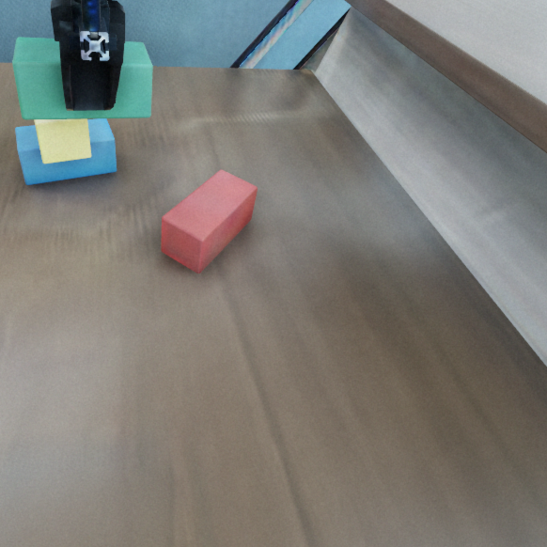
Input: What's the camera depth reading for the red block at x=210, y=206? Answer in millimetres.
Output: 247 millimeters
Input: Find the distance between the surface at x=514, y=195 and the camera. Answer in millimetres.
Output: 255 millimeters
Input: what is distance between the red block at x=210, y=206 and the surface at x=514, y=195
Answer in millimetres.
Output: 176 millimeters
